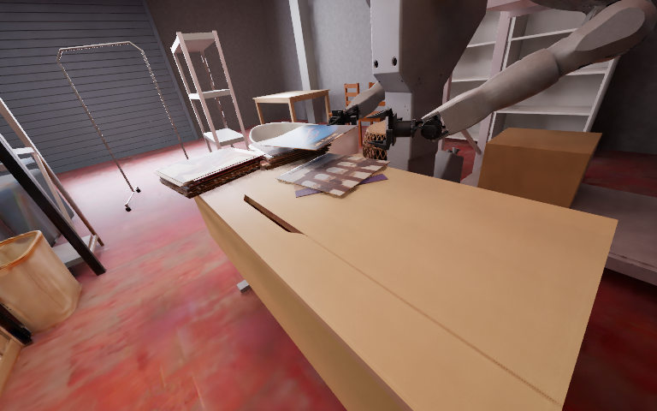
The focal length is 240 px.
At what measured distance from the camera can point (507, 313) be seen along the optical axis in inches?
13.85

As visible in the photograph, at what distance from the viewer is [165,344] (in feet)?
3.97

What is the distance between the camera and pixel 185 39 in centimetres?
195.8

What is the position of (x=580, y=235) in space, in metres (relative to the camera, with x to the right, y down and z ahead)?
(0.492, 0.059, 0.470)

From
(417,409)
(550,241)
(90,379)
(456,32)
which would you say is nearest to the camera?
(417,409)

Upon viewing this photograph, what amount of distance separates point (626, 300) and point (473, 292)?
1386 millimetres

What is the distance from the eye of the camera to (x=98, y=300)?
1.54m

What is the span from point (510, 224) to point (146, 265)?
7.214 feet

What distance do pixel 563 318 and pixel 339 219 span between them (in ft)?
1.43

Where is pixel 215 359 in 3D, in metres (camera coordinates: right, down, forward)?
(-0.525, 0.711, 1.114)

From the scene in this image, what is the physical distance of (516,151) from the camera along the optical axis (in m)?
1.50

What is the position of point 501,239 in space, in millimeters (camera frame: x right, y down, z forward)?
(352, 69, 489)

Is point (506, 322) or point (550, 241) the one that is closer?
point (506, 322)

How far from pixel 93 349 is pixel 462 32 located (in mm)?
2212

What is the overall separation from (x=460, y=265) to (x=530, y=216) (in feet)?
0.82

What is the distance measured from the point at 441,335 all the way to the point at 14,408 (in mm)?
1803

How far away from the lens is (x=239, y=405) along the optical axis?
94.2cm

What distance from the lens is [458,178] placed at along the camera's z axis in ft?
4.19

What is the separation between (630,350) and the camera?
93.9cm

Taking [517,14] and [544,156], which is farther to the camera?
[517,14]

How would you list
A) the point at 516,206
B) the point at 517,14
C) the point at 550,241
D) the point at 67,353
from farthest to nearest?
the point at 517,14 → the point at 67,353 → the point at 516,206 → the point at 550,241

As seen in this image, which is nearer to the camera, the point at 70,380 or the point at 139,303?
the point at 70,380

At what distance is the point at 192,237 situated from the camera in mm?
2055
